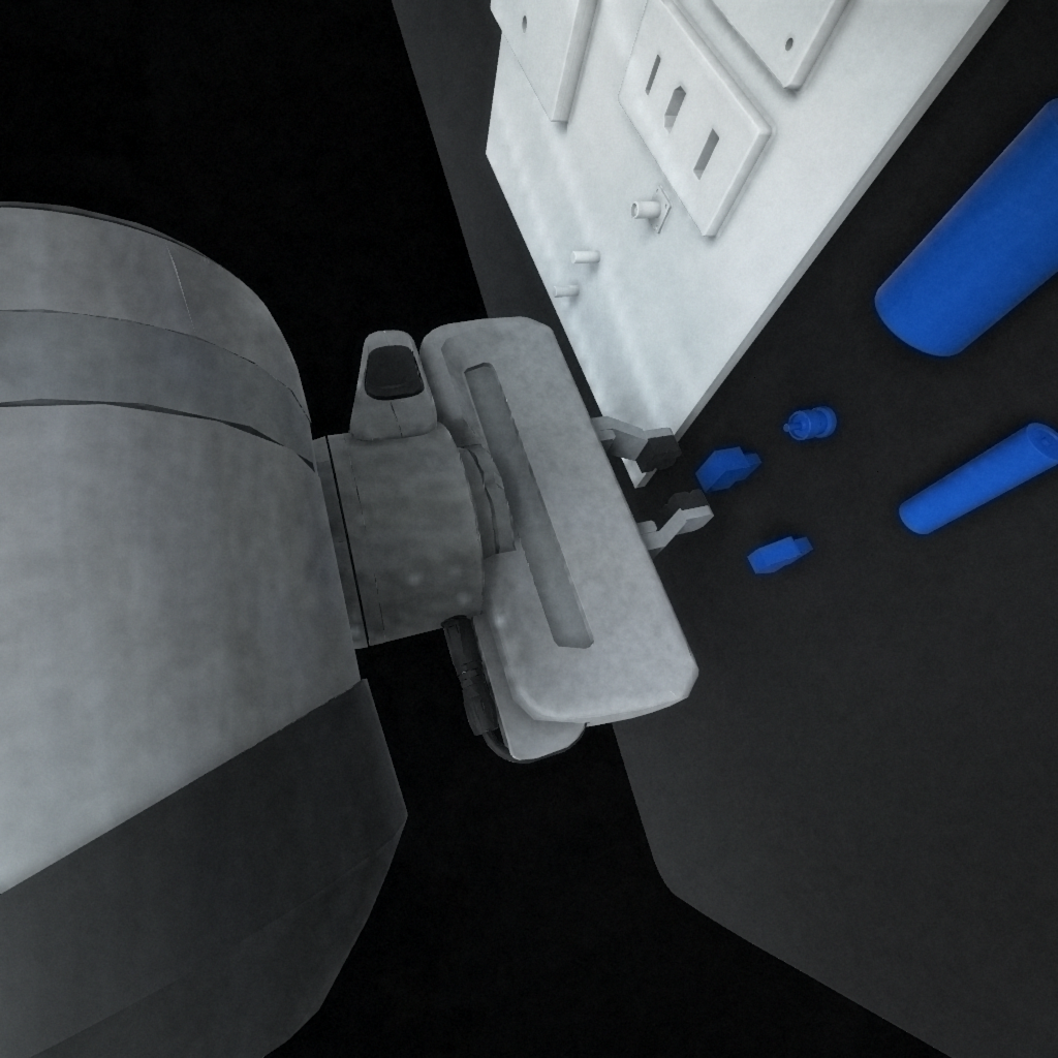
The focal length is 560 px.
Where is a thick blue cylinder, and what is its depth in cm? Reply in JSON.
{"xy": [952, 292], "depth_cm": 16.2}
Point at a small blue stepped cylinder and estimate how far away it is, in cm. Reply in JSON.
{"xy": [798, 422], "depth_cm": 24.5}
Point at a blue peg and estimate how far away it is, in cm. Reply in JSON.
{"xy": [799, 548], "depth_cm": 26.7}
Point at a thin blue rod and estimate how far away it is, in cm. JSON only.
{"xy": [1020, 453], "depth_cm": 16.9}
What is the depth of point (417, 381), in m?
0.235
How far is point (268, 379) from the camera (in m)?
0.129
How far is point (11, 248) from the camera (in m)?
0.102
